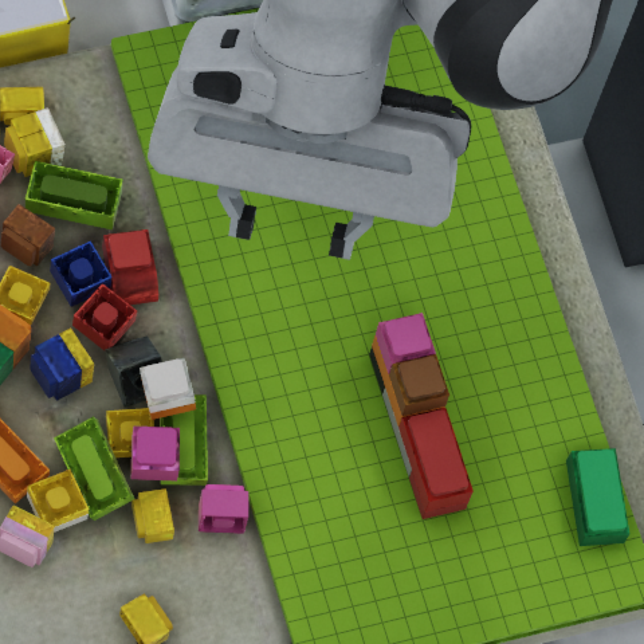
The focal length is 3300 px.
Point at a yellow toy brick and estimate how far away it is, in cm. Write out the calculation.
Position in the image: (140, 615)
Edge pixels: (131, 631), (163, 610)
Span in pixels = sqrt((163 - 131)^2 + (631 - 610)^2) = 38 px
Actual span ≈ 2.6 cm
Depth = focal length * actual span / span in pixels = 3300 * 2.6 / 38 = 225.8 cm
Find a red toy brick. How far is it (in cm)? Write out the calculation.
Position in the image: (122, 256)
Edge pixels: (123, 232), (138, 304)
Span in pixels = sqrt((138 - 123)^2 + (304 - 232)^2) = 74 px
Actual span ≈ 5.2 cm
Depth = focal length * actual span / span in pixels = 3300 * 5.2 / 74 = 231.9 cm
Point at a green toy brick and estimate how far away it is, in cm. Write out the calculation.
Position in the image: (599, 525)
Edge pixels: (590, 449), (605, 544)
Span in pixels = sqrt((605 - 590)^2 + (544 - 449)^2) = 96 px
Actual span ≈ 6.6 cm
Depth = focal length * actual span / span in pixels = 3300 * 6.6 / 96 = 226.9 cm
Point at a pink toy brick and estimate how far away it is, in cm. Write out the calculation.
Position in the image: (213, 506)
Edge pixels: (198, 509), (248, 509)
Span in pixels = 248 - 198 = 50 px
Actual span ≈ 3.4 cm
Depth = focal length * actual span / span in pixels = 3300 * 3.4 / 50 = 224.4 cm
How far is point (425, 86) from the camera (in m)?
2.400
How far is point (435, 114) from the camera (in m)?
2.109
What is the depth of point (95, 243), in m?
2.335
